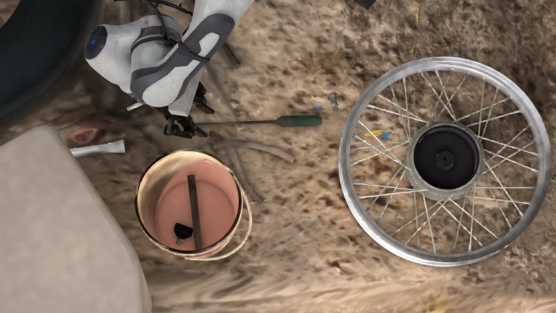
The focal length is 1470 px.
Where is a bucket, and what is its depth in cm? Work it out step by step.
Position in the image: (160, 207)
Edges: (145, 233), (238, 181)
Span in pixels = sqrt((238 - 145)**2 + (233 - 181)**2) = 107 px
Real span ~ 20.8 cm
Distance = focal length * real span / span in pixels = 1470 * 20.8 / 107 = 285.8 cm
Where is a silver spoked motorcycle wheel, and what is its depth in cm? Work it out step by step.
Position in the image: (454, 161)
Edges: (369, 86), (519, 236)
Span in pixels = sqrt((519 - 369)**2 + (236 - 86)**2) = 212 px
Real span ~ 43.7 cm
Distance = focal length * real span / span in pixels = 1470 * 43.7 / 212 = 303.0 cm
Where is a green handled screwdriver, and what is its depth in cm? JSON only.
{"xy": [313, 119], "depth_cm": 306.9}
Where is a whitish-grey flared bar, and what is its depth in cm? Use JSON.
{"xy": [89, 151], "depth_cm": 305.4}
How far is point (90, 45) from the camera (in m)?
2.718
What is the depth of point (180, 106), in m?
2.772
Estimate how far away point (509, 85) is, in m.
3.059
